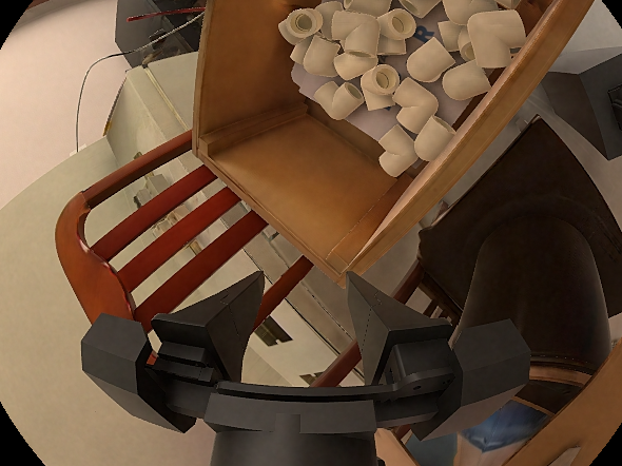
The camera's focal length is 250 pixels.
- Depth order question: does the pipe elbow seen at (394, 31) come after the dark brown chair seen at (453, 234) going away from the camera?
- no
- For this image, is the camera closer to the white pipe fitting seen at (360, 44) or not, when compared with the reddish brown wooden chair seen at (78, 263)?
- yes
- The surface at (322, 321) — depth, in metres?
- Looks like 0.565 meters.
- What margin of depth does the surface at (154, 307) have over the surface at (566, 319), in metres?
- by 0.115 meters
